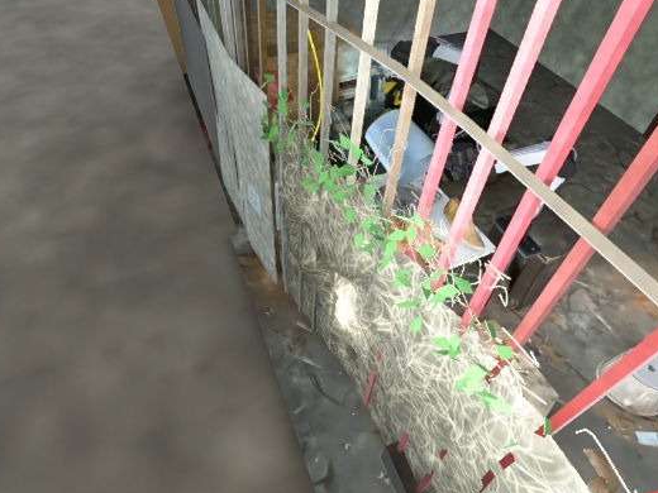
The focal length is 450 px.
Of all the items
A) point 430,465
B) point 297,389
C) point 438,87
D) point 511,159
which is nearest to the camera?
point 511,159

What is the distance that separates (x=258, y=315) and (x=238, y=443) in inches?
24.25

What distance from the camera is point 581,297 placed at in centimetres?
249.8

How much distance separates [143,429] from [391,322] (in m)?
1.258

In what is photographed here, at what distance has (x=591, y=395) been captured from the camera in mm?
786

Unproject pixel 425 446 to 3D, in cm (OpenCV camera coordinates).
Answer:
(31.1, 64.9, 148.5)

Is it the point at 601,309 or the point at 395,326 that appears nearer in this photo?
the point at 395,326

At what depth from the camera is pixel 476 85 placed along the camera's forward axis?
2919 mm

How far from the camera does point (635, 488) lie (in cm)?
186.0

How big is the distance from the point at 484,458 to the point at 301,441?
92.9 centimetres

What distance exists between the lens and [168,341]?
2.198m

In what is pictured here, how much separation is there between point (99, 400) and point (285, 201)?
123.9cm

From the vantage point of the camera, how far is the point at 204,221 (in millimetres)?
2736

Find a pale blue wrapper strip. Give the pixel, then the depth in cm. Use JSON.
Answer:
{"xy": [649, 439], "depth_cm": 198.1}

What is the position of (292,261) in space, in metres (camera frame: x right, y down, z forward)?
(-0.175, 0.068, 2.137)

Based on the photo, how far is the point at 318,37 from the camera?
2739 millimetres

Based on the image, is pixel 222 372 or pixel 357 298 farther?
pixel 222 372

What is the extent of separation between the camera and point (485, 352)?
103.6 cm
